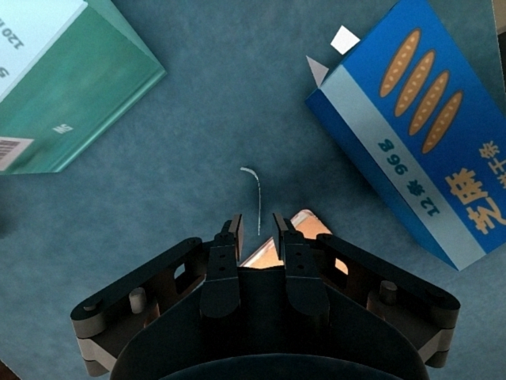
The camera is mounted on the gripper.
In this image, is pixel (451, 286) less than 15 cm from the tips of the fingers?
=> No.
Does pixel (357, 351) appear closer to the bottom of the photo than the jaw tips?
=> Yes.
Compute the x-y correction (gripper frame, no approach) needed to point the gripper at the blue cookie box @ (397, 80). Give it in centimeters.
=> Right 10.5 cm / up 11.4 cm.
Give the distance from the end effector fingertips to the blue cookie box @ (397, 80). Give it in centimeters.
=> 15.6 cm.
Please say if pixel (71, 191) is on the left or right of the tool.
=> Left.
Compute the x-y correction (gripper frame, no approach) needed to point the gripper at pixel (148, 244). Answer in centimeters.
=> Left 12.8 cm / down 4.7 cm.
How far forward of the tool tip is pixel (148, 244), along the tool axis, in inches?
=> 2.2 in.
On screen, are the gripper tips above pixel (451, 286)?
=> Yes.
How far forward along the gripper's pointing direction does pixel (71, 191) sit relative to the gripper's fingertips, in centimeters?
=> 5.6 cm.
